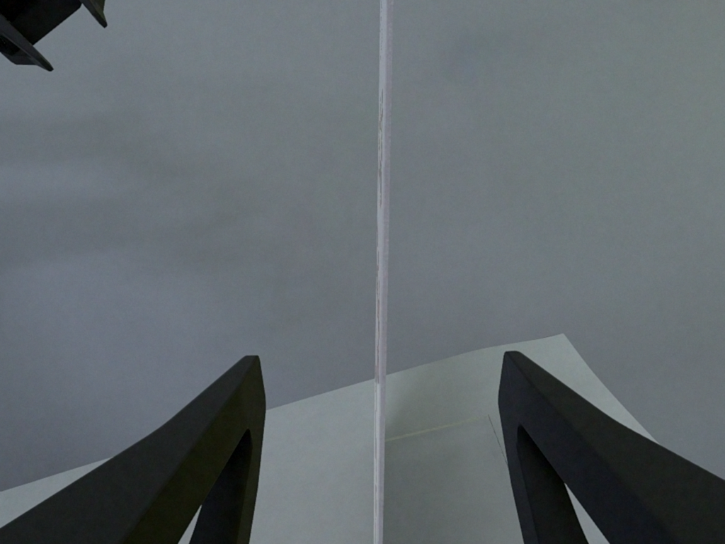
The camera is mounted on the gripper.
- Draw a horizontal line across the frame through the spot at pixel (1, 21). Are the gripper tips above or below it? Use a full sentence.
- The gripper tips appear below the spot at pixel (1, 21) in the frame.
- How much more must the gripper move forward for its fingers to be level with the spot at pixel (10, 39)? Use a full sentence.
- Moving straight along its axis, the tool tip reaches the level of the spot at pixel (10, 39) after 0.311m.
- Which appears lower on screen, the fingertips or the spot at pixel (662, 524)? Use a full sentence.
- In the photo, the spot at pixel (662, 524) appears lower than the fingertips.
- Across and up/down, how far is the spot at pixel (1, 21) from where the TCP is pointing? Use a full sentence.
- For the TCP to aim directly at the spot at pixel (1, 21), the required in-plane correction is 0.244m to the left and 0.026m up.
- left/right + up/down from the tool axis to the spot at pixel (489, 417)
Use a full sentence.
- Depth aside, aligning with the spot at pixel (489, 417) needs a move of 0.076m to the right and 0.184m down.
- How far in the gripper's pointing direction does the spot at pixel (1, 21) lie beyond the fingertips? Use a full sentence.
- Counting only the direction the gripper points, the spot at pixel (1, 21) is ahead of the jaw tips by 0.317m.
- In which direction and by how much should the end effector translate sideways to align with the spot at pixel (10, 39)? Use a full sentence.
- To be in line with the spot at pixel (10, 39), the fingertips should slide 0.238m to the left.
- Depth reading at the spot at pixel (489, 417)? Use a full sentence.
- Seen from the camera, the spot at pixel (489, 417) lies at a depth of 0.356m.
